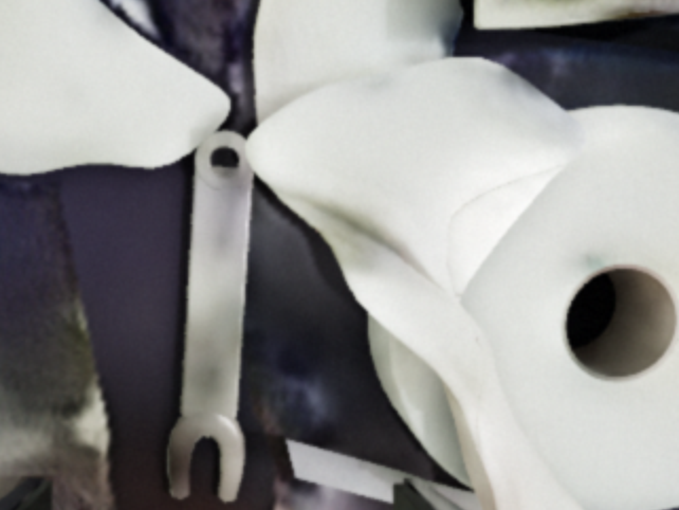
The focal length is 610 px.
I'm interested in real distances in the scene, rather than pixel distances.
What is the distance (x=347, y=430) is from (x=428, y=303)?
72 millimetres

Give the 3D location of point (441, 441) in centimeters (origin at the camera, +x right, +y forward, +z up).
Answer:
(2.7, 20.1, -5.6)

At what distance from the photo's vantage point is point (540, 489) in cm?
19.9

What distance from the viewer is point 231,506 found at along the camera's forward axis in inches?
8.72

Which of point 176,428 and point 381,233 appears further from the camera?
point 176,428

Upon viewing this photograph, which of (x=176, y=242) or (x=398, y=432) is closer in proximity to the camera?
(x=176, y=242)

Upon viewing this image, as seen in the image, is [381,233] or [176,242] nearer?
[381,233]

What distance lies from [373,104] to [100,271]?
10.5cm

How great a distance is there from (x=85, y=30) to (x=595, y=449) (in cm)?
20.5

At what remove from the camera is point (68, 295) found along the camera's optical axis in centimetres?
19.9

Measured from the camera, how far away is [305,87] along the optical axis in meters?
0.201

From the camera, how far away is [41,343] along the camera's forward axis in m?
0.199

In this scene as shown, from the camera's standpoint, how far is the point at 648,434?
21.4 cm

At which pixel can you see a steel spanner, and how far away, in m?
(221,303), 0.204 m

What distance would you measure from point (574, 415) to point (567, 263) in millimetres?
47

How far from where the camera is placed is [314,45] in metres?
0.200

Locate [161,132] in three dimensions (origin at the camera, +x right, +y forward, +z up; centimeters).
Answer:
(-5.9, 19.0, 4.0)

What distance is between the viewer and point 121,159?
18.9 centimetres
